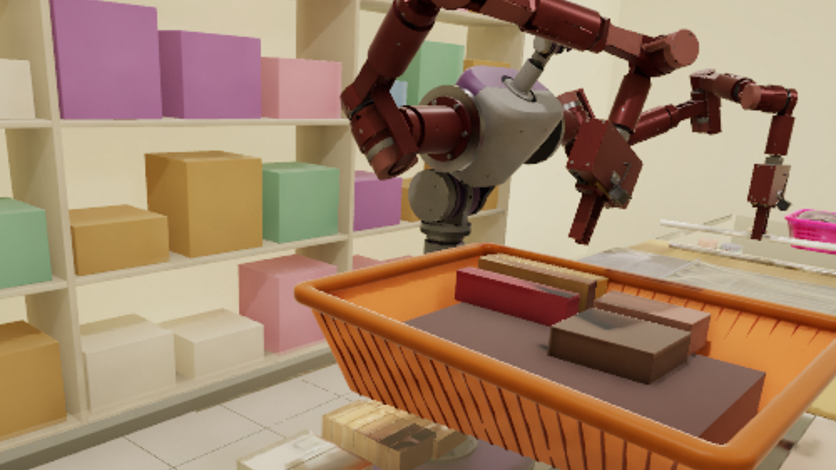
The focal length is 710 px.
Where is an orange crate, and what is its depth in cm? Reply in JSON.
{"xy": [382, 296], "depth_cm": 94.8}
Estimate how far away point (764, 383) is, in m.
0.86
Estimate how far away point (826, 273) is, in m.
1.62
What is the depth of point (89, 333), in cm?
249.5
